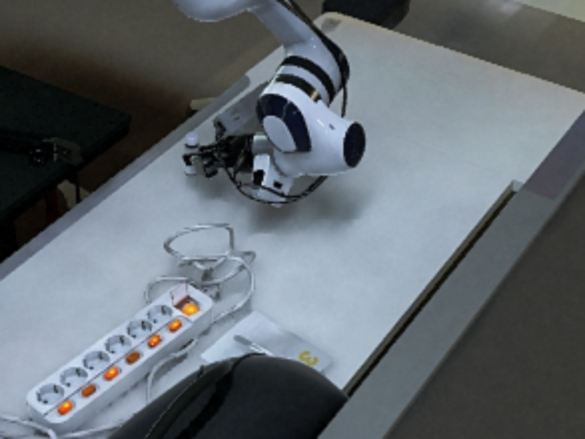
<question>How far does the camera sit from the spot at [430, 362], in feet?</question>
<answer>The camera sees the spot at [430, 362] at a depth of 3.6 feet.</answer>
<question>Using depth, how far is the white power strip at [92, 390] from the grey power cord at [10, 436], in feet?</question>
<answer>The real-world distance between the white power strip at [92, 390] and the grey power cord at [10, 436] is approximately 0.4 feet.</answer>
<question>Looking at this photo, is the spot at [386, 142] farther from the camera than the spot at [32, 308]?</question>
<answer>Yes</answer>
